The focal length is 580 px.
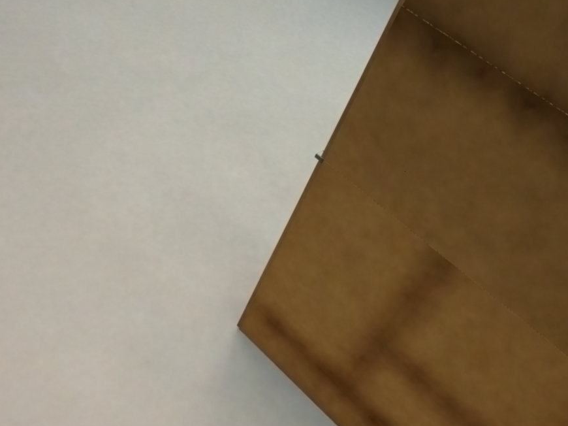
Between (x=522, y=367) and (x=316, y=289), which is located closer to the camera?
(x=522, y=367)

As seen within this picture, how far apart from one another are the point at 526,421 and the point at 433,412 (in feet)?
0.575

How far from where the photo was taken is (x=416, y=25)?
829mm

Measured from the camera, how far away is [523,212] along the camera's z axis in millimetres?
834

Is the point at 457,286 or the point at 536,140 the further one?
the point at 457,286

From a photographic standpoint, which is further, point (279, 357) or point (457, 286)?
point (279, 357)

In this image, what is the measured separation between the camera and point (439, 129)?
86.6 cm

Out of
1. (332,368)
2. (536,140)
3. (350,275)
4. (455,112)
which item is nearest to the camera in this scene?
(536,140)

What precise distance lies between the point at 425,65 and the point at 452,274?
0.341 metres

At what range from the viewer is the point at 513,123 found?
0.795 m

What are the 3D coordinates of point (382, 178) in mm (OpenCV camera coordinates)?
(165, -58, 961)

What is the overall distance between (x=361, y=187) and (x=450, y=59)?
26.9 centimetres

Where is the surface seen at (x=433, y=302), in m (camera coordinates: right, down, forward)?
(0.257, 0.154, 0.991)

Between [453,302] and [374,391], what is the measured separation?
11.83 inches

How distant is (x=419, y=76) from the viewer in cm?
85.4

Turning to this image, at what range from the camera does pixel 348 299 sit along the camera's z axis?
111.0 centimetres

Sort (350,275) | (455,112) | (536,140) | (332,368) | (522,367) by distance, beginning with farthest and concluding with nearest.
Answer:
(332,368) > (350,275) > (522,367) > (455,112) > (536,140)

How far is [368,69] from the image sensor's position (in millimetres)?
906

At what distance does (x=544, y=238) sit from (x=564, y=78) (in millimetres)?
230

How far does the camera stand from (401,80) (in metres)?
0.874

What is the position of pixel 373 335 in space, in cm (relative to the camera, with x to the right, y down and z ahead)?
(17.2, 23.4, 110.4)

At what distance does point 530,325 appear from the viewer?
0.894 metres

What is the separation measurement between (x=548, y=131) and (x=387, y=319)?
1.507 feet
